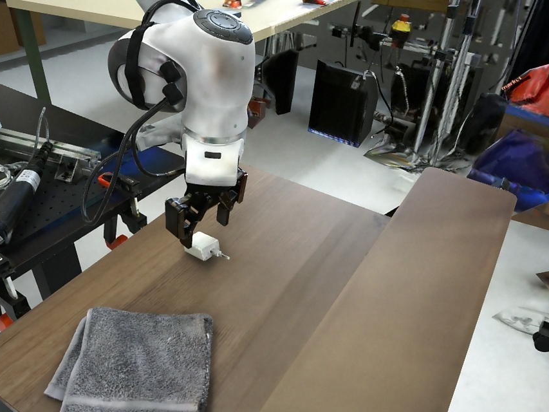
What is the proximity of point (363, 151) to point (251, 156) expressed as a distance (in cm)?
60.6

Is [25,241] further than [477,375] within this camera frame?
No

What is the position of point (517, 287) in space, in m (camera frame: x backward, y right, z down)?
(-1.782, 0.900, 0.302)

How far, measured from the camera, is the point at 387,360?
487 millimetres

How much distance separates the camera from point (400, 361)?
48.7 centimetres

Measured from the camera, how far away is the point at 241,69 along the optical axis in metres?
0.541

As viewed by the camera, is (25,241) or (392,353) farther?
(25,241)

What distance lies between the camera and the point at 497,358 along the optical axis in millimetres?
1517

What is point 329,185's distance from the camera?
7.457 feet

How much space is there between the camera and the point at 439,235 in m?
0.659

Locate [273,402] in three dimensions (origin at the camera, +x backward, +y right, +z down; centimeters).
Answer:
(-43.9, -0.1, 18.2)

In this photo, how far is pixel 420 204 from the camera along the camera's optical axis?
28.17 inches

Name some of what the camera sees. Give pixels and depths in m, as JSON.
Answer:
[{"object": "black cylinder", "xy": [1, 215], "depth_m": 0.740}, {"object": "white charger", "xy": [204, 249], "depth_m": 0.755}]

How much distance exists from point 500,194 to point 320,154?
1.777 meters

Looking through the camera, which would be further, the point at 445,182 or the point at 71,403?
the point at 445,182

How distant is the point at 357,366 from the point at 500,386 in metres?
1.187

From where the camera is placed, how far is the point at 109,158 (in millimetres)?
626

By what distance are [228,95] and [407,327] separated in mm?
332
